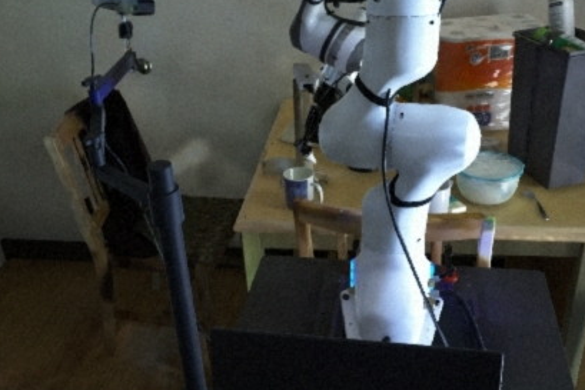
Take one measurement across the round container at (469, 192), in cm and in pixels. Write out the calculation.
Actual size ~ 12.9 cm
Edges: (459, 188), (514, 190)
Size in the image = sqrt((514 - 459)**2 + (190 - 188)**2) = 55 px
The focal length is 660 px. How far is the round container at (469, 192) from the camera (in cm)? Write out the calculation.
Depth = focal length * actual size / size in the image = 660 * 12.9 / 55 = 154.8 cm
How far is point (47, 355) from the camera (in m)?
2.460
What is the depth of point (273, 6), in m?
2.262
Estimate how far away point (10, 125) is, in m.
2.718
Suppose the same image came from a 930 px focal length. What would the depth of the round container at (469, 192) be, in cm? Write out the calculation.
Depth = focal length * actual size / size in the image = 930 * 12.9 / 55 = 218.1 cm
